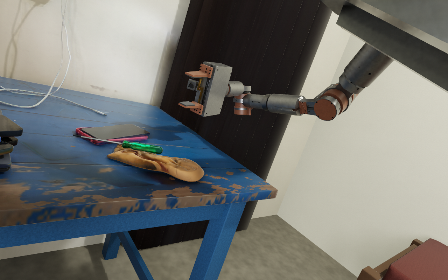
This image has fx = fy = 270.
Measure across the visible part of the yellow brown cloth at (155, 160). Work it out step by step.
Real size: about 20.2 cm
Endpoints: (114, 149), (203, 174)
Apparent size = sqrt((203 - 114)^2 + (174 - 149)^2) = 92 px
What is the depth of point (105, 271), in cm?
121.1
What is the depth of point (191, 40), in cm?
113.8
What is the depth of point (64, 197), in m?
0.377
